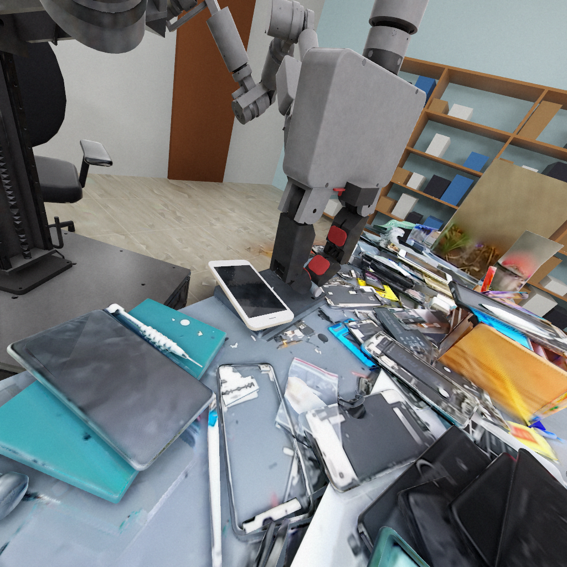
Question: Which of these two is further from the camera: pixel (x=283, y=205), pixel (x=431, y=304)?
Answer: That would be pixel (x=431, y=304).

Question: Need to know if the dark grey battery at (x=392, y=321) is further from the camera than the open phone at (x=416, y=368). (Y/N)
Answer: Y

Question: distance camera pixel (x=81, y=283)
[cm]
Answer: About 71.4cm from the camera.

Question: In this picture, how far from the camera is pixel (x=172, y=366) (cm)?
Answer: It's about 22.6cm away.

Question: Pixel (x=41, y=99) closer than 220cm to the lens? (Y/N)
Answer: Y

Question: What depth would a depth sensor at the camera report for pixel (x=60, y=121) (cm)?
Answer: That's 120.2cm.

Question: How far is pixel (x=453, y=310) from me, looking through this camera (cm)?
Answer: Estimated at 55.1cm.

